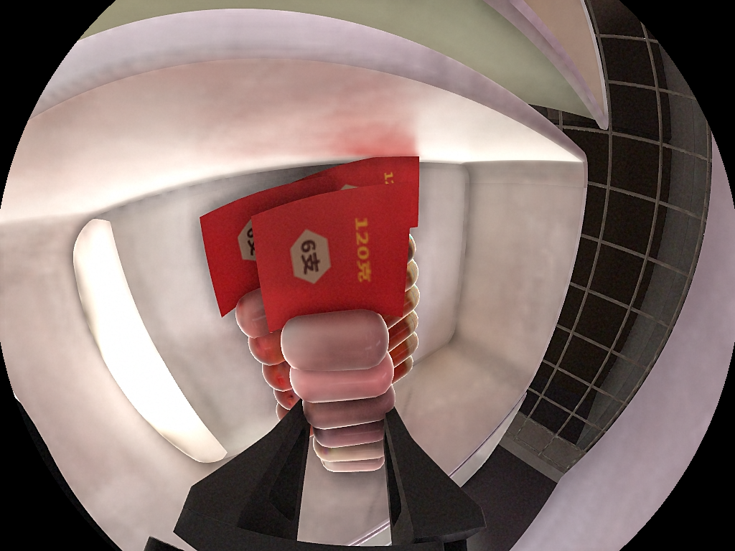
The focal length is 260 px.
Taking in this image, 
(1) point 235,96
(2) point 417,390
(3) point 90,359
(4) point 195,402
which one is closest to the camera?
(1) point 235,96

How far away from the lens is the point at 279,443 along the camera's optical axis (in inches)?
2.95

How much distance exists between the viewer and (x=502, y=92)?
0.040 m

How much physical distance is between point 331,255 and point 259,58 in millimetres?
69

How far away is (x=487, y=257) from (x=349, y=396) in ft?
0.549

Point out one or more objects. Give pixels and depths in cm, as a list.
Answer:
- sausage pack [328,236]: 8.3 cm

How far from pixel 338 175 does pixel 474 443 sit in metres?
0.205

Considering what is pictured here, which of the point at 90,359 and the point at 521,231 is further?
the point at 521,231

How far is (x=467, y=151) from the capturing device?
11.5 centimetres

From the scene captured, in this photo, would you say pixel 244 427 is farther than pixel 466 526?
Yes

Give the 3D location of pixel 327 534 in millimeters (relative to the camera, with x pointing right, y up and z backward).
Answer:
(-24, -158, -98)

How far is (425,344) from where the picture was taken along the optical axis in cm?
22.9

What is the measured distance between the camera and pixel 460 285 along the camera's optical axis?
23.0 cm

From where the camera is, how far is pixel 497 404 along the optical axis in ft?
0.605

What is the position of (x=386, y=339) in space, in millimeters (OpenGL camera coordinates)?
(7, -22, -87)

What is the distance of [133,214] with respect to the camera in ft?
0.243

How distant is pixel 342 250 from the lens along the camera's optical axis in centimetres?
8.4

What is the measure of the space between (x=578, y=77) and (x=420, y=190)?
0.125 metres
